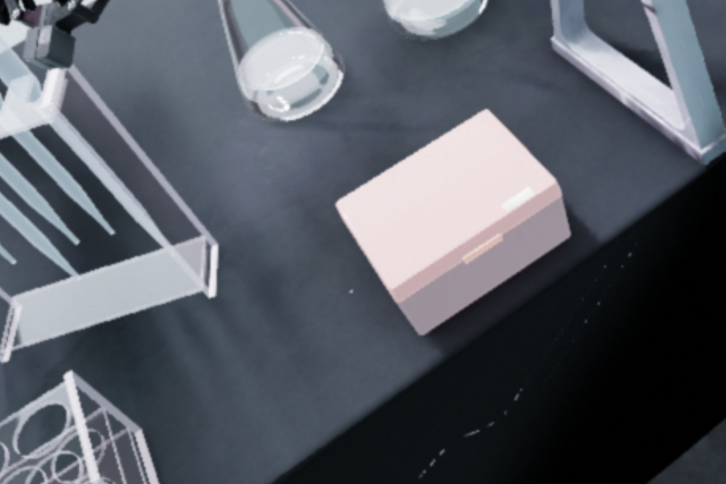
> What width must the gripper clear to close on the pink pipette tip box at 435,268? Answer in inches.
4.5
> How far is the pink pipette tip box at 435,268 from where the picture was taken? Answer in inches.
19.8
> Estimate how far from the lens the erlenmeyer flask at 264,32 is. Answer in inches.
25.7
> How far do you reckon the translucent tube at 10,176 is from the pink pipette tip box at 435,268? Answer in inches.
10.1
